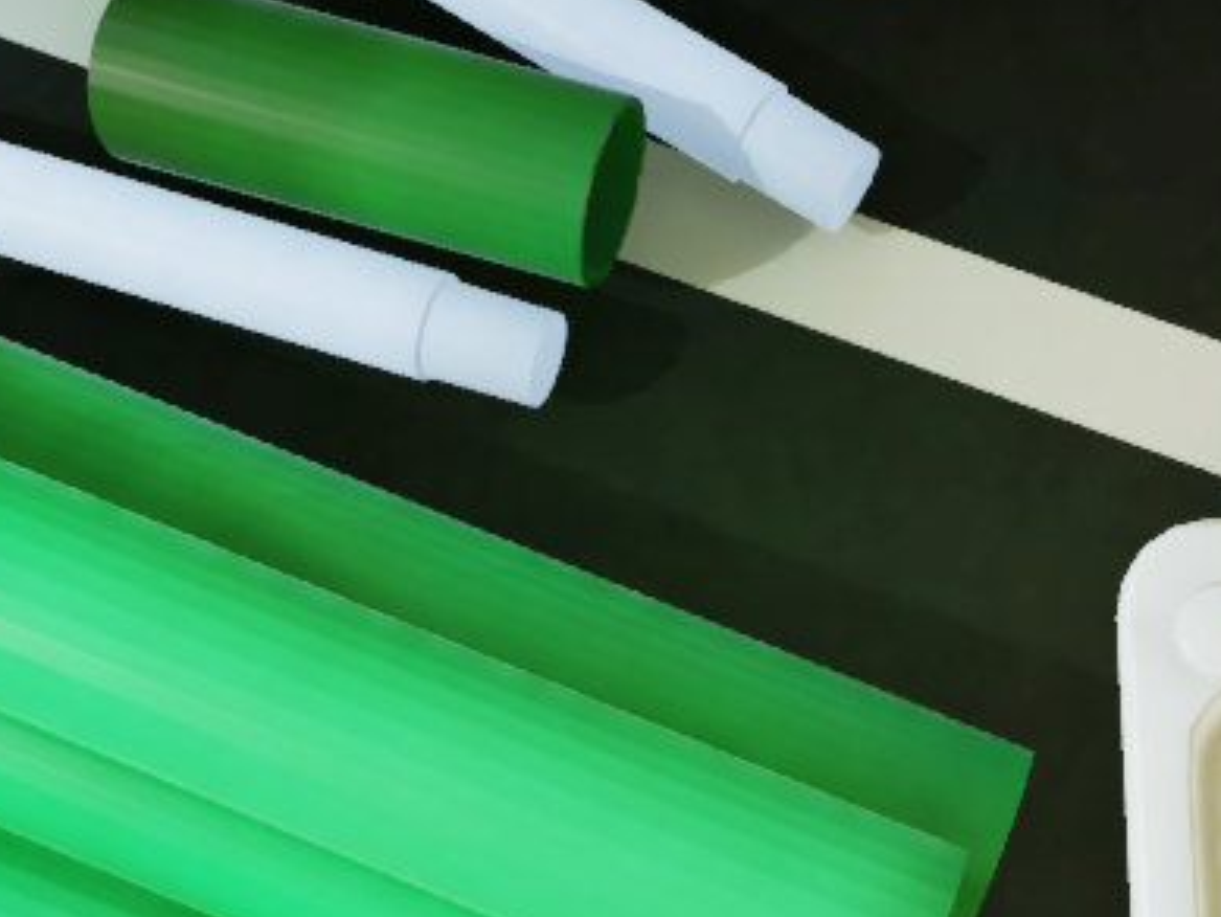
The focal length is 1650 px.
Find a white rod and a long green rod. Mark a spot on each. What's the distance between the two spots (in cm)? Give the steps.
White rod: pixel (199, 259), depth: about 25.3 cm
Long green rod: pixel (484, 748), depth: about 20.1 cm
Difference across the image: about 8.7 cm
Depth difference = 25.3 - 20.1 = 5.2 cm
Total distance = sqrt(difference across the image^2 + depth difference^2) = sqrt(8.7^2 + 5.2^2) = 10.1 cm
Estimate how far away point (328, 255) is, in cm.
25.3
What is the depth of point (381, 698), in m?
0.203
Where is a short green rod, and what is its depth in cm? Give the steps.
Position in the image: (519, 186)
Opposite edges: (91, 52), (637, 198)
Span in the image = sqrt((637 - 91)^2 + (198 - 52)^2) = 565 px
Physical span: about 8.4 cm
Depth = focal length * physical span / span in the image = 1650 * 8.4 / 565 = 24.5 cm
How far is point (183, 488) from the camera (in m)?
0.232
